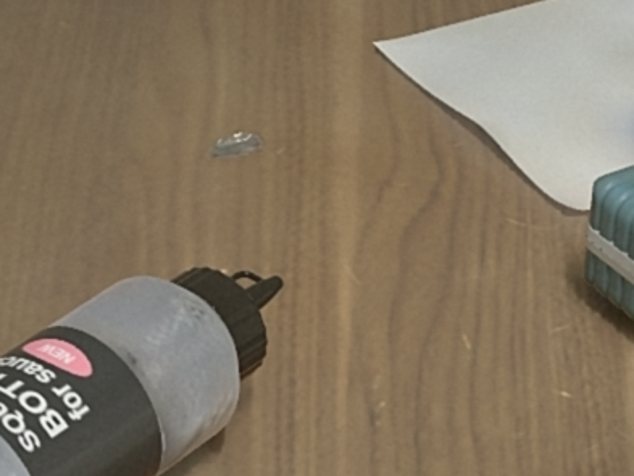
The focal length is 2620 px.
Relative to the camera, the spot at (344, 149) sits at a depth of 1080 mm.
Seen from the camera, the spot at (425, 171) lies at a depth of 1067 mm.
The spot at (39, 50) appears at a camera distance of 1141 mm.
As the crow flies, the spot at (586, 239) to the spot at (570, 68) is 178 mm.
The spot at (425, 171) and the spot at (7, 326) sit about 193 mm from each other.
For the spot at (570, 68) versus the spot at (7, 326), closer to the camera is the spot at (7, 326).
